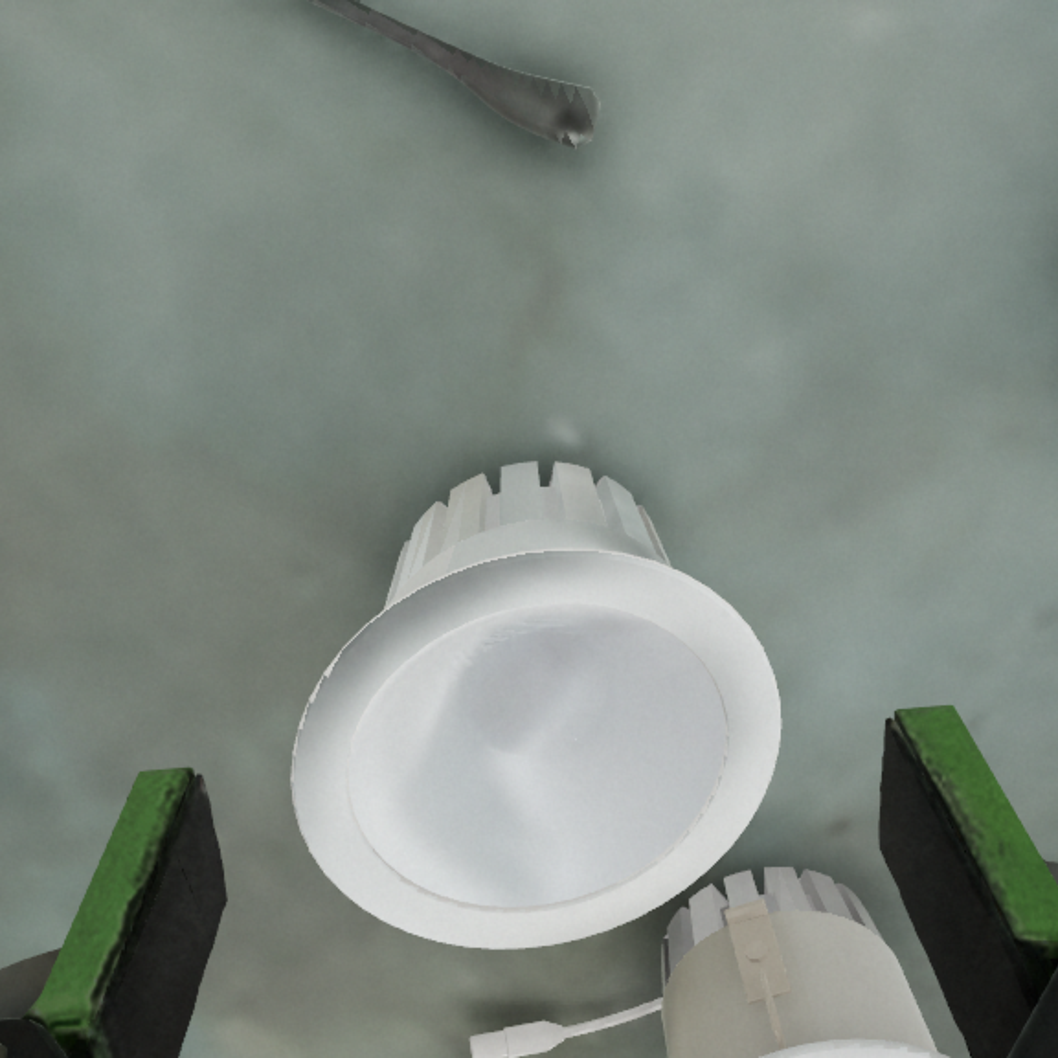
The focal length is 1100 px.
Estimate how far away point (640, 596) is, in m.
0.144
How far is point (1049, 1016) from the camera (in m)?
0.095
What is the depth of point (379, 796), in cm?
15.8
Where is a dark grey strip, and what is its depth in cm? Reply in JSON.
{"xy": [535, 114], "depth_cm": 15.9}
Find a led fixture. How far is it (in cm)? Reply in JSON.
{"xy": [792, 979], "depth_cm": 20.7}
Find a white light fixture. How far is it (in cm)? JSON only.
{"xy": [528, 673], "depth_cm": 16.4}
